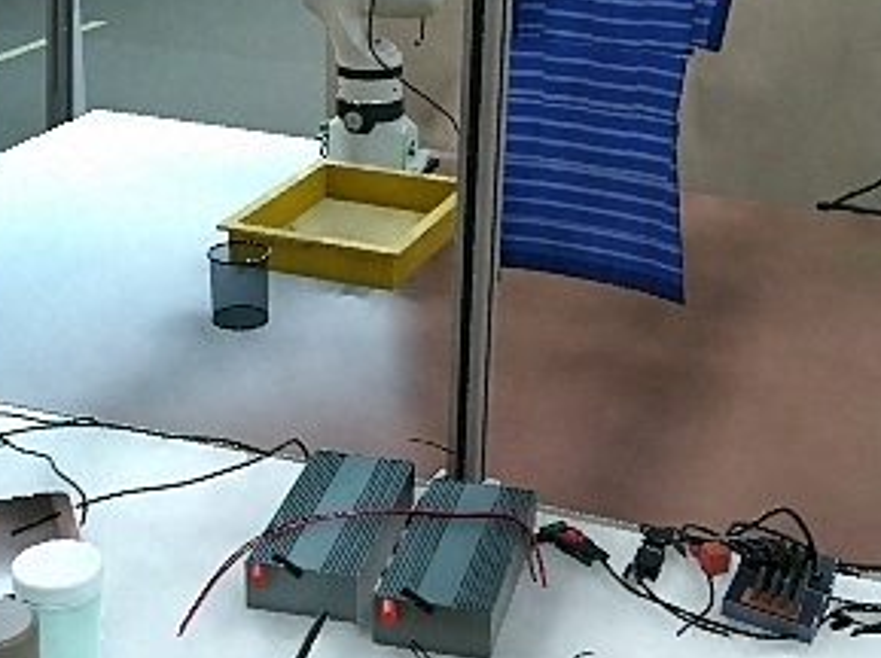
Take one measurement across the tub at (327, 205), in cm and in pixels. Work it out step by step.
Real span ~ 33.0 cm
Edge pixels: (240, 208), (447, 238)
Span in the image = sqrt((447 - 240)**2 + (238 - 208)**2) = 209 px
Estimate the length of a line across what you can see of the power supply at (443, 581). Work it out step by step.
Real span ~ 12.4 cm
Edge pixels: (390, 562), (508, 605)
Span in the image = sqrt((508 - 390)**2 + (605 - 562)**2) = 126 px
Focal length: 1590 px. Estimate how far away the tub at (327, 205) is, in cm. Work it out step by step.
Depth = focal length * real span / span in the image = 1590 * 33.0 / 209 = 251.1 cm
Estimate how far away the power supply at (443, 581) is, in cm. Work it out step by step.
Depth = focal length * real span / span in the image = 1590 * 12.4 / 126 = 156.5 cm
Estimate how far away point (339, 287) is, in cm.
237.4
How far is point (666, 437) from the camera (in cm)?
196.1
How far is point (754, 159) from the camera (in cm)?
353.2
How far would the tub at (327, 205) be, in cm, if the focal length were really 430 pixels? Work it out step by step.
Depth = focal length * real span / span in the image = 430 * 33.0 / 209 = 67.9 cm
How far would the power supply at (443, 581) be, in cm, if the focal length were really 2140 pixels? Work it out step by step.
Depth = focal length * real span / span in the image = 2140 * 12.4 / 126 = 210.6 cm
